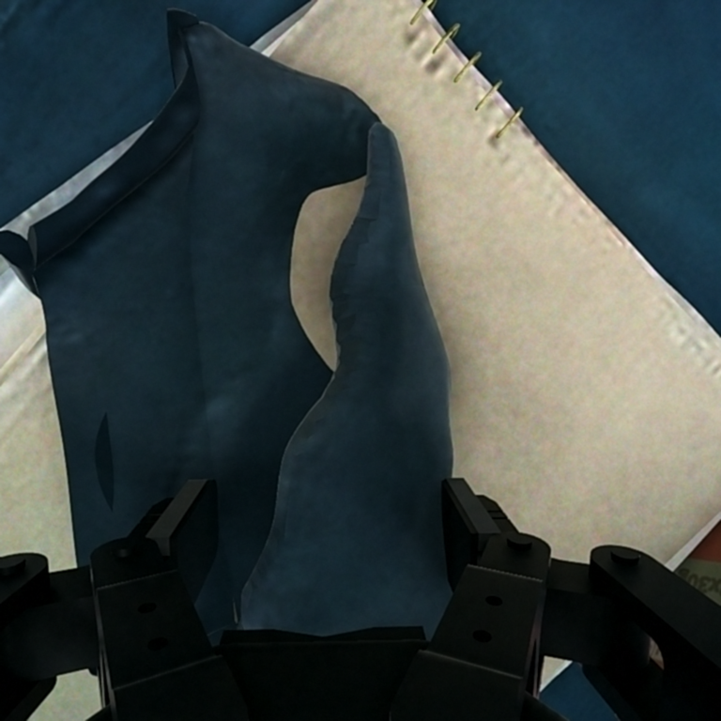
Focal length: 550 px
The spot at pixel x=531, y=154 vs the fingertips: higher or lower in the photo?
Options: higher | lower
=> higher
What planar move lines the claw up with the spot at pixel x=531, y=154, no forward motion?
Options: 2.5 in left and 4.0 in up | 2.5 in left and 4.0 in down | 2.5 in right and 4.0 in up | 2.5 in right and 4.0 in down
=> 2.5 in right and 4.0 in up
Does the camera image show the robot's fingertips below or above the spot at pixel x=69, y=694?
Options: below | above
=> above
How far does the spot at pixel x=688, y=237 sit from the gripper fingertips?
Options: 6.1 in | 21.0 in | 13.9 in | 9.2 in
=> 6.1 in
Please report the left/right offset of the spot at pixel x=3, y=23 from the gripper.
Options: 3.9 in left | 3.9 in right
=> 3.9 in left
